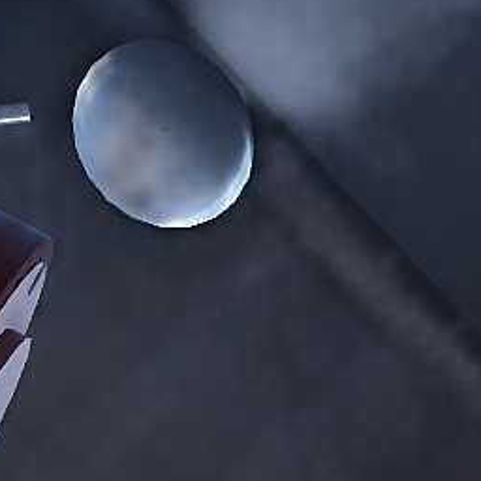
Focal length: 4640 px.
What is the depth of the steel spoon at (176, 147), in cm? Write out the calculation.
Physical span ≈ 2.9 cm
Edge pixels: (94, 64), (232, 203)
Span in pixels = sqrt((232 - 94)^2 + (203 - 64)^2) = 196 px
Depth = focal length * physical span / span in pixels = 4640 * 2.9 / 196 = 68.7 cm
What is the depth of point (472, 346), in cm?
68.0
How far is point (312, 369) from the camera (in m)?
0.681
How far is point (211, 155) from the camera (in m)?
0.679
